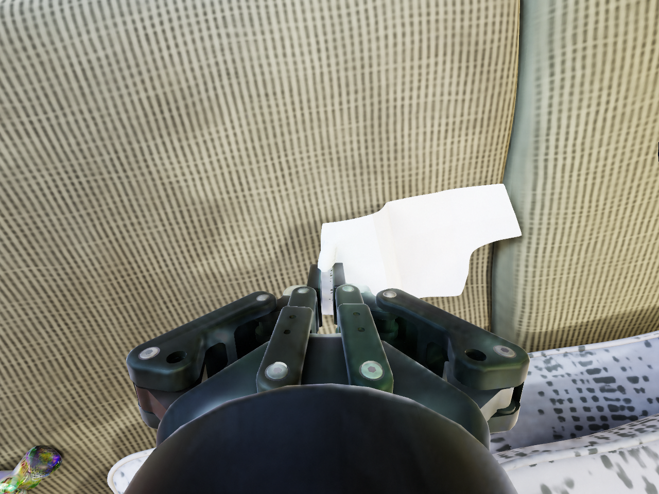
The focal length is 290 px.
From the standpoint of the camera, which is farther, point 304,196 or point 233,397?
point 304,196

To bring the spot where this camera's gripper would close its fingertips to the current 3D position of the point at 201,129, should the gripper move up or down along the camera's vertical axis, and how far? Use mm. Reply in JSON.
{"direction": "up", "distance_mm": 95}

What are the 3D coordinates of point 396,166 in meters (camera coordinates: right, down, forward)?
(0.048, -0.058, 0.207)

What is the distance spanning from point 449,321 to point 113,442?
340 mm

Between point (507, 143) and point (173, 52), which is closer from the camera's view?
point (173, 52)

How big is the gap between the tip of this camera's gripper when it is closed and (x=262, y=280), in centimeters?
7.8

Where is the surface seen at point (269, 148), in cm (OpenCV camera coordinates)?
(-4.1, -6.6, 19.3)

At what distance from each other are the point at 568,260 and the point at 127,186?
33.3cm

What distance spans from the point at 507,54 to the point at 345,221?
153 millimetres

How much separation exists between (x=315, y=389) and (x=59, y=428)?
34.7cm

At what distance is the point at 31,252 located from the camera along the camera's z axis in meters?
0.20

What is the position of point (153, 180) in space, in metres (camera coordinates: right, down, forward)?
(-0.118, -0.045, 0.192)

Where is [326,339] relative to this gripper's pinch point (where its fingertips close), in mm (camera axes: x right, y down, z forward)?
(1, 13, -78)

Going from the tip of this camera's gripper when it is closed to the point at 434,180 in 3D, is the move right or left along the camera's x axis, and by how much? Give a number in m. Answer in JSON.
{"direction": "right", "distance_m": 0.080}

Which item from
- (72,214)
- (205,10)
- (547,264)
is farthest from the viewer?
(547,264)

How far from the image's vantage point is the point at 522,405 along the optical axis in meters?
0.22

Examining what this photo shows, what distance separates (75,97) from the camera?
0.17 m

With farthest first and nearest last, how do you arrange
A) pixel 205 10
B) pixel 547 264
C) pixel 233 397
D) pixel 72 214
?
pixel 547 264, pixel 72 214, pixel 205 10, pixel 233 397

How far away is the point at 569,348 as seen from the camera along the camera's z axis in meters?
0.23

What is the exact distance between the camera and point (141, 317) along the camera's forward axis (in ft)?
0.77

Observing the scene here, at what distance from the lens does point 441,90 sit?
0.617 ft

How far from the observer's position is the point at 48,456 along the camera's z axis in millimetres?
248

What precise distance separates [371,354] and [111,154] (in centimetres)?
20.4

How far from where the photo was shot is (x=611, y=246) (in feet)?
0.73

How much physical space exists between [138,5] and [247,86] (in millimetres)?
73

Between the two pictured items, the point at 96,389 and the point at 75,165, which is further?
the point at 96,389

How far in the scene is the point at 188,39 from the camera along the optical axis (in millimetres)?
170
